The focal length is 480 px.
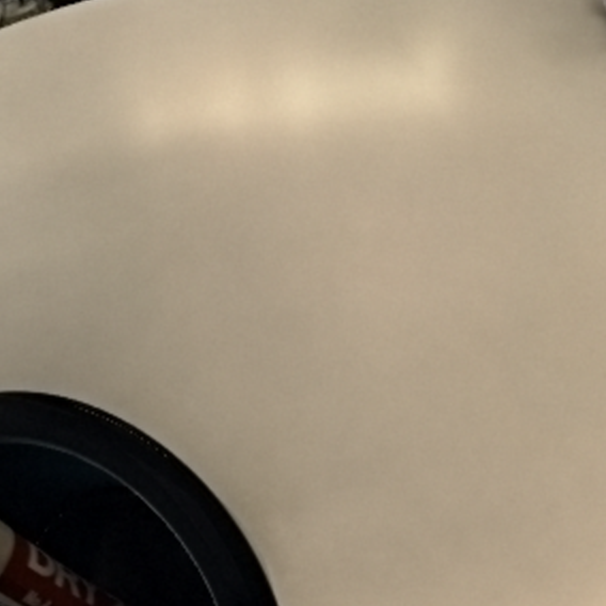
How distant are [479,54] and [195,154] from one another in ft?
0.69

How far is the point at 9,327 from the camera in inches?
7.28

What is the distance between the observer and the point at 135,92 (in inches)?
10.03

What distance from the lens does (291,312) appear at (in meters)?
0.19

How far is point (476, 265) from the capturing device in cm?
20.6

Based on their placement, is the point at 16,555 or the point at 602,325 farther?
the point at 602,325

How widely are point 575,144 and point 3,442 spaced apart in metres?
0.31

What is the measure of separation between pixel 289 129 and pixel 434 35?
0.15 m

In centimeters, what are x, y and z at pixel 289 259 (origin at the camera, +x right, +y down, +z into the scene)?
(-0.6, -1.9, 20.4)

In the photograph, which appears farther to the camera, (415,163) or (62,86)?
(62,86)

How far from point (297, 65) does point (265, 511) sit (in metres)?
0.25

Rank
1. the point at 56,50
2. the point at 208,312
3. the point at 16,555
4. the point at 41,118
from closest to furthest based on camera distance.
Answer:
the point at 16,555 < the point at 208,312 < the point at 41,118 < the point at 56,50

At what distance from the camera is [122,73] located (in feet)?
0.87

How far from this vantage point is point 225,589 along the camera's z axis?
68 millimetres

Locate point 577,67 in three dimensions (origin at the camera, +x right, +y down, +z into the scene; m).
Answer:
(0.211, -0.180, 0.292)

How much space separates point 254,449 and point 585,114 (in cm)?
29.2

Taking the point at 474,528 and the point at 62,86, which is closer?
the point at 474,528

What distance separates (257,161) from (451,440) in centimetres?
15.8

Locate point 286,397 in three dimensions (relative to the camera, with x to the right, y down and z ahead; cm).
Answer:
(-0.6, 3.6, 17.7)

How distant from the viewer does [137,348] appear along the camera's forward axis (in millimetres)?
183

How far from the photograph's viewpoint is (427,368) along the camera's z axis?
18.4cm

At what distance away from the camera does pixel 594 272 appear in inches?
8.19

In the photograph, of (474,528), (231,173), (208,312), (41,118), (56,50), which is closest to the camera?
(474,528)
